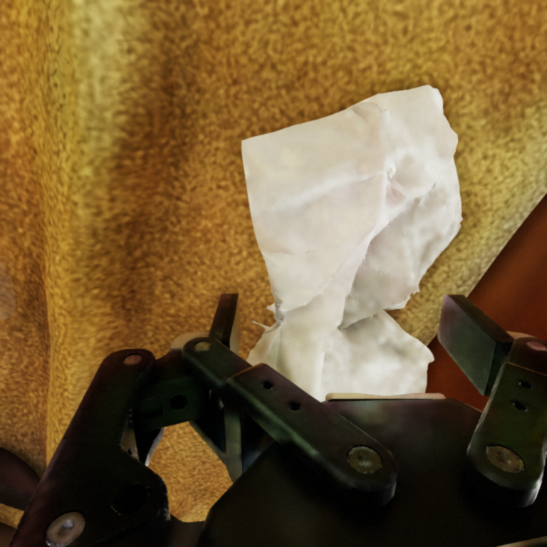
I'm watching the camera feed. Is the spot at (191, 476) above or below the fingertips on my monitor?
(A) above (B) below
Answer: B
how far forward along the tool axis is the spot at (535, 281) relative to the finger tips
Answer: 0.7 inches.
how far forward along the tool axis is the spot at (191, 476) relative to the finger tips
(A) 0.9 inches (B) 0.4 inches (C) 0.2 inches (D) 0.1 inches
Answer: A
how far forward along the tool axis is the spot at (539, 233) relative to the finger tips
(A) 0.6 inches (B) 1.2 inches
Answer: A
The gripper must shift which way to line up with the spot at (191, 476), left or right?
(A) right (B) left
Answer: B
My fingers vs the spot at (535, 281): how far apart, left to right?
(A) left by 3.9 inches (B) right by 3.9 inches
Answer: B
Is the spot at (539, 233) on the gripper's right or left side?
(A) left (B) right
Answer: B
